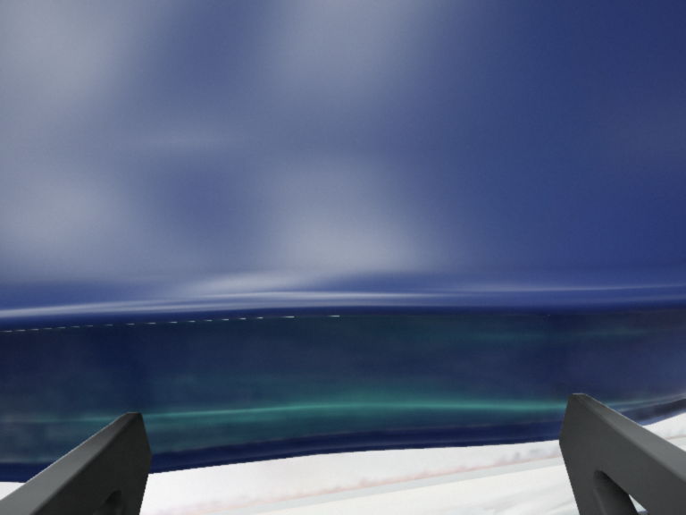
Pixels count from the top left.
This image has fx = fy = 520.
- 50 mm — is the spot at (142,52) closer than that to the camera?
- No.
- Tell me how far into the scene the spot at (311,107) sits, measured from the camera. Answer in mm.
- 90 mm.
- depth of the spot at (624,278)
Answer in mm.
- 87 mm.
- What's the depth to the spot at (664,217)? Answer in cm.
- 9.1 cm.
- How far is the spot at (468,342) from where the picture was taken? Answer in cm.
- 10.2 cm.
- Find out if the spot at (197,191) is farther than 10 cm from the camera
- No.
